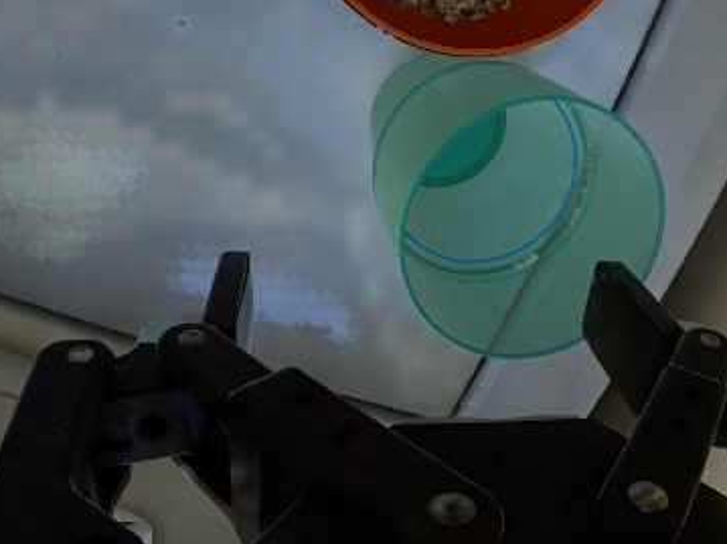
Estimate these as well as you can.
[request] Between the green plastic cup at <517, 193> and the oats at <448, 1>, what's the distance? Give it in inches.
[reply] ~3.6 inches.
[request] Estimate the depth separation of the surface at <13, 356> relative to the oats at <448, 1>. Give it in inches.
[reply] ~3.7 inches.
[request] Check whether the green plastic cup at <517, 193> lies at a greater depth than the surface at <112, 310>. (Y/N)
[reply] N.
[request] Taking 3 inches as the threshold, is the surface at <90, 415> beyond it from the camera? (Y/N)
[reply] Y.
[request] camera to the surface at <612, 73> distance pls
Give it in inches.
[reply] ~12.4 inches.
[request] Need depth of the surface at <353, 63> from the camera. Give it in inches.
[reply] ~11.8 inches.
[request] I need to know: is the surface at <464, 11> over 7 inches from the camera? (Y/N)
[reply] Y.
